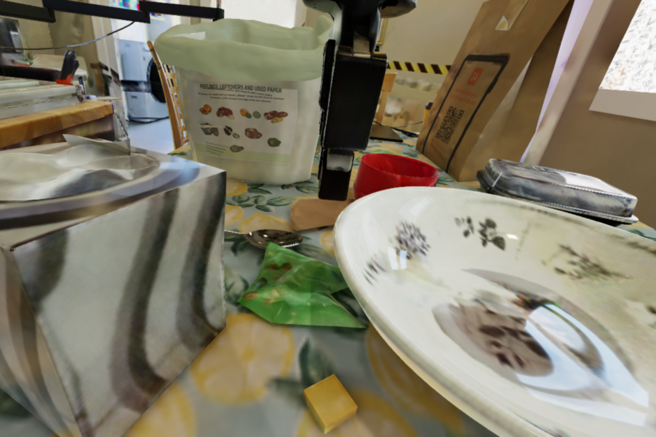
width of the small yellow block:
2.5 centimeters
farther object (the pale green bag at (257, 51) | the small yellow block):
the pale green bag
